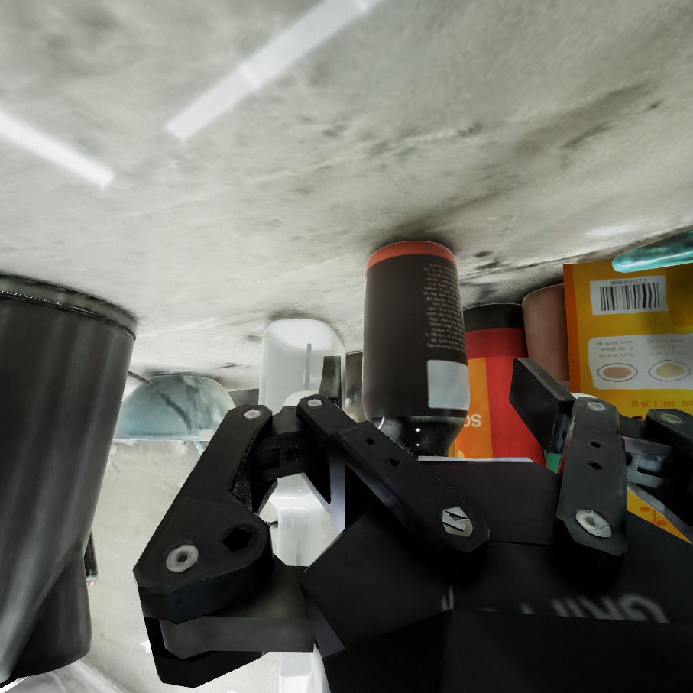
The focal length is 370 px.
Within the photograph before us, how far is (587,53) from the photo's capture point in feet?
0.31

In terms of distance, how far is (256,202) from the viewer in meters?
0.16

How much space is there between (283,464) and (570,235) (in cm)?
17.2

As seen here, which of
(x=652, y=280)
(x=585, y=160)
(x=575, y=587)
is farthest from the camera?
(x=652, y=280)

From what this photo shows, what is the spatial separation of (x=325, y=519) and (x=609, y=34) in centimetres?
62.0

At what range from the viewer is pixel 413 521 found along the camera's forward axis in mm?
73

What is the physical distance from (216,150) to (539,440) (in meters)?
0.15

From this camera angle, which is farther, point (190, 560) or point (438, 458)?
point (438, 458)

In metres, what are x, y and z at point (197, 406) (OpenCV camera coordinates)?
(-0.220, 0.086, 0.552)

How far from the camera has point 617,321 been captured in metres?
0.20

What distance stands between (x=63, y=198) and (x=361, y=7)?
144 millimetres

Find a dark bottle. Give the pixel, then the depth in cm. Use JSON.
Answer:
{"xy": [399, 403], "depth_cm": 16.4}

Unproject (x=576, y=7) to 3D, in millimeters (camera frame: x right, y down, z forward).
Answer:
(54, -80, 85)

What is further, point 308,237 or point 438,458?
point 308,237

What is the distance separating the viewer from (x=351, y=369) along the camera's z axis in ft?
1.38

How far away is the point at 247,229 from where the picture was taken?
0.18m

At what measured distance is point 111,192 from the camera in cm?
15.2

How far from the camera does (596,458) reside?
0.09 metres
